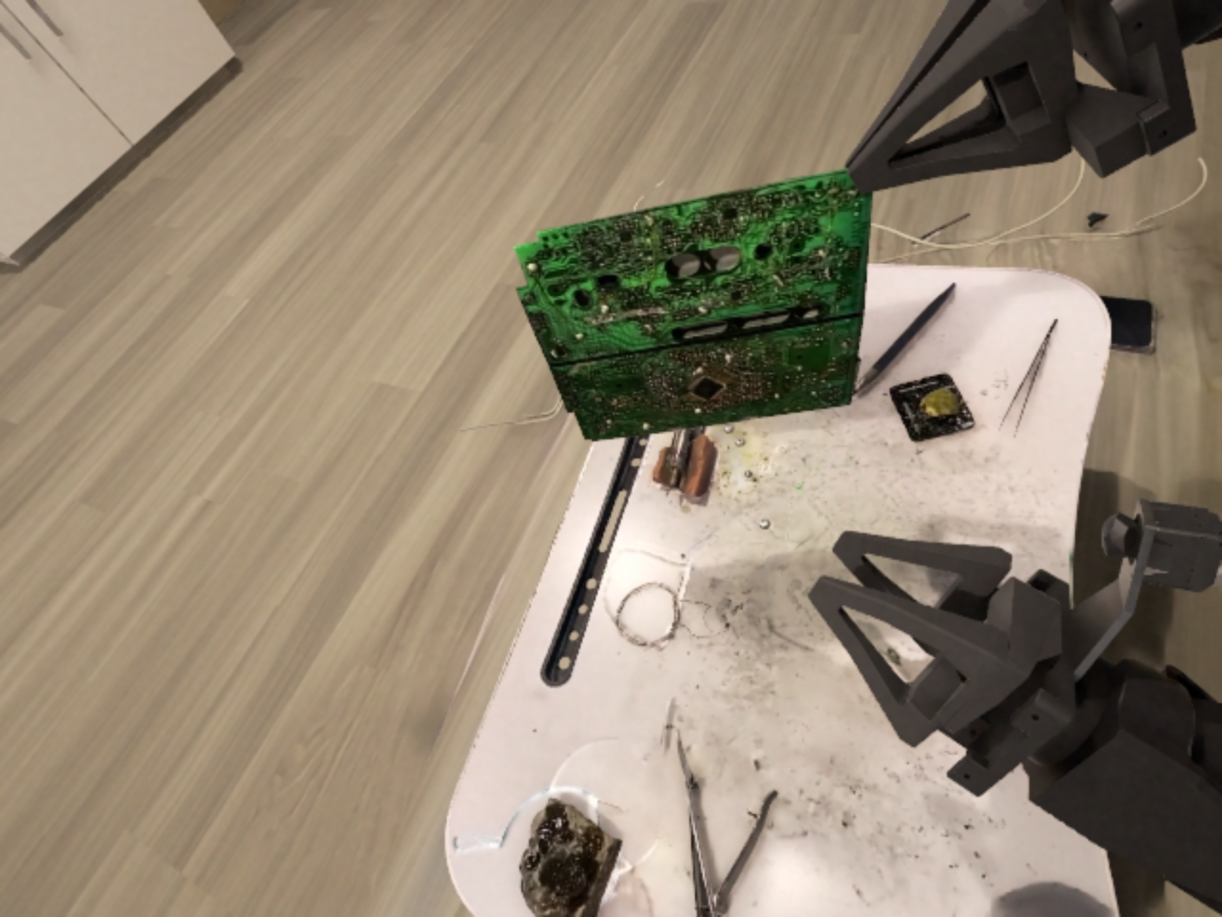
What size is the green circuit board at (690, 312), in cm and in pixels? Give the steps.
Physical size: about 17.7 cm
Edges: (536, 338), (866, 283)
Size in pixels = sqrt((866 - 536)^2 + (338 - 283)^2) = 335 px
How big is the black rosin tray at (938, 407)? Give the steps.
Physical size: about 5.0 cm
Edges: (901, 417), (963, 397)
Size in pixels = sqrt((963 - 901)^2 + (417 - 397)^2) = 65 px
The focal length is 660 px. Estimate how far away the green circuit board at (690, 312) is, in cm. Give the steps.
Distance from the camera = focal length * physical size / size in pixels = 660 * 17.7 / 335 = 34.9 cm
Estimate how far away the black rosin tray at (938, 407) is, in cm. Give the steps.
Distance from the camera = focal length * physical size / size in pixels = 660 * 5.0 / 65 = 50.8 cm
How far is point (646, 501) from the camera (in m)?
0.551
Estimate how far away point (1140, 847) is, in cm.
26.8
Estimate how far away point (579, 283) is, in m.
0.339
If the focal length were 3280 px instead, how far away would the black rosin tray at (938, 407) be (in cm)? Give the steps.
Distance from the camera = focal length * physical size / size in pixels = 3280 * 5.0 / 65 = 252.3 cm
